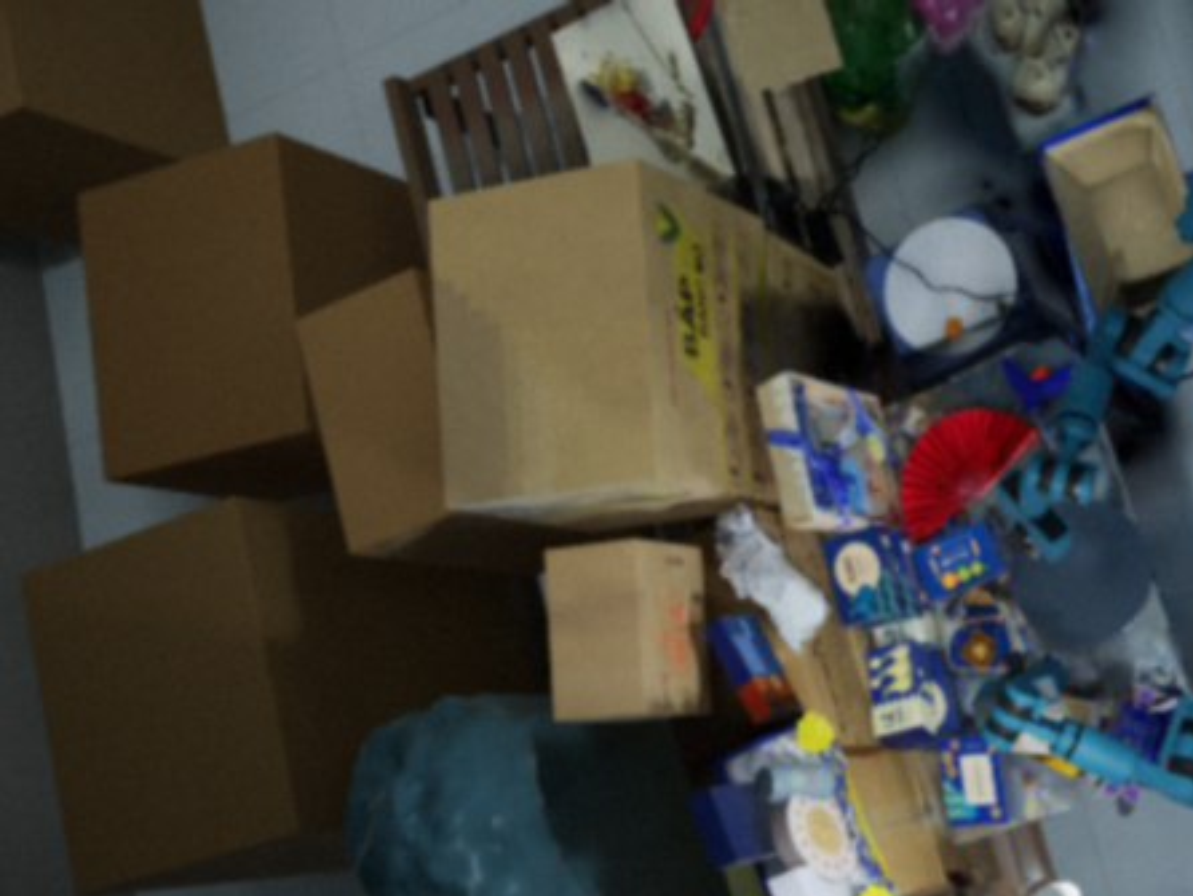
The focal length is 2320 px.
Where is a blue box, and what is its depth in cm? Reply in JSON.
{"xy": [988, 766], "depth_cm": 391.0}
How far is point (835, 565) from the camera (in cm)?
398.3
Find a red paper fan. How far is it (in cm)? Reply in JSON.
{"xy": [945, 464], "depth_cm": 405.1}
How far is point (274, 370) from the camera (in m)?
4.72
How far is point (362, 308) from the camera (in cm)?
410.0
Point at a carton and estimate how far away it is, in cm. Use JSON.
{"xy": [643, 645], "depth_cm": 369.2}
